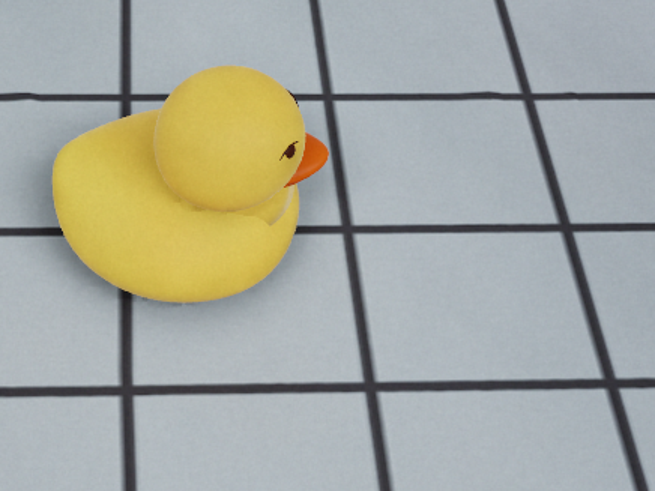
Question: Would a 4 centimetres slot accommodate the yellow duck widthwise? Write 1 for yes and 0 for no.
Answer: 0

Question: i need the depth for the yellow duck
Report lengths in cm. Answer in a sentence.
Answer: The yellow duck sits 23.7 centimetres from the camera.

